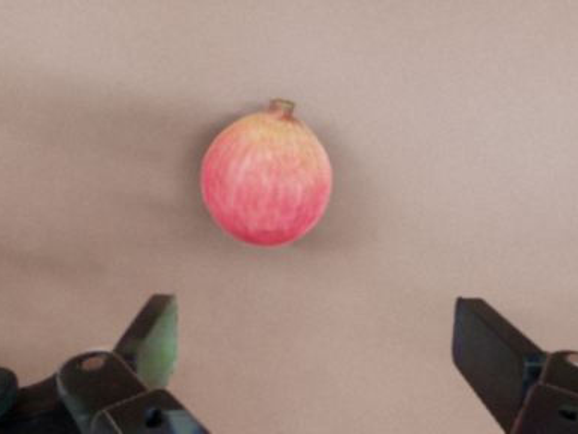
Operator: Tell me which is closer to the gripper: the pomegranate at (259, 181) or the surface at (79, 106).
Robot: the pomegranate at (259, 181)
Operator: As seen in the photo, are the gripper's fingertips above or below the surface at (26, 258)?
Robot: below
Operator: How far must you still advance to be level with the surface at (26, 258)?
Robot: 15.6 cm
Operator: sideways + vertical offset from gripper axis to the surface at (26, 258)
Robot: 19.2 cm left, 2.7 cm down
